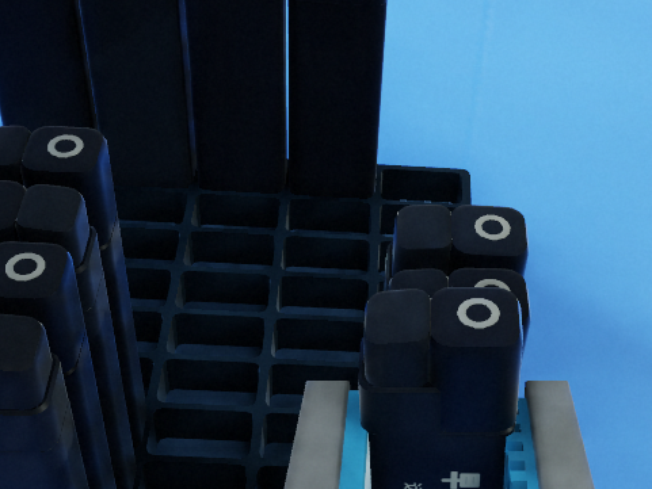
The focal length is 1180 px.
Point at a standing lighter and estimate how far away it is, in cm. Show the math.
Position in the image: (237, 18)
Edge pixels: (190, 82), (285, 81)
Apparent span = sqrt((285 - 190)^2 + (82 - 81)^2) = 95 px
True span ≈ 2.0 cm
Depth = focal length * true span / apparent span = 1180 * 2.0 / 95 = 24.8 cm
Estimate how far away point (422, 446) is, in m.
0.152
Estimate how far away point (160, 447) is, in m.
0.233
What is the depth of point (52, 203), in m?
0.166
